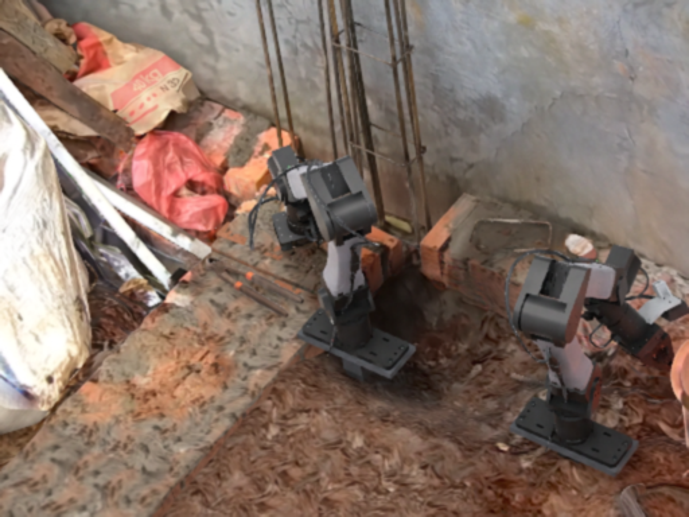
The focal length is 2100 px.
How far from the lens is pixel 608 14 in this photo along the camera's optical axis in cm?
354.5

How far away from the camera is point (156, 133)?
4.265 metres

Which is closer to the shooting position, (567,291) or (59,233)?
(567,291)

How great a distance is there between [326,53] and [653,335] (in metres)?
0.829

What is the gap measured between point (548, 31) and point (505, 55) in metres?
0.131

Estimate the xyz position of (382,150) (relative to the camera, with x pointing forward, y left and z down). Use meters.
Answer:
(4.174, -0.076, -0.216)

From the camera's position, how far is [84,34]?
4361 mm

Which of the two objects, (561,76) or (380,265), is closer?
(561,76)

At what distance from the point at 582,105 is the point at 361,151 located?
625 mm

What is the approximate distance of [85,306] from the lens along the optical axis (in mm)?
3932

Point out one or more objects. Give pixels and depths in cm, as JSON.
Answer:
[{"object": "dark brown plank", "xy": [47, 82], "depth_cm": 422.6}, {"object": "long white strip", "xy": [162, 276], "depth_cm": 413.0}, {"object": "rusty steel rebar cage", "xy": [408, 50], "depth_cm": 385.9}, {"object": "torn paper bag", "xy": [117, 80], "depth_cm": 431.3}, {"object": "red plastic bag", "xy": [185, 177], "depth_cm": 421.4}]

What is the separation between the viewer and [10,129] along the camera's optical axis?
3.954m

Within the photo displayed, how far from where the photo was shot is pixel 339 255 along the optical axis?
359.4 centimetres

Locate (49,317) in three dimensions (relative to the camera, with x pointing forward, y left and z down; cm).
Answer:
(385.7, 54.3, 10.8)

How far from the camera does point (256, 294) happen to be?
155.26 inches

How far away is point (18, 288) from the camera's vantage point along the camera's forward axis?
3840 millimetres

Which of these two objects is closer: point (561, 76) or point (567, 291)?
point (567, 291)

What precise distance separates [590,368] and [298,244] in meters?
0.676
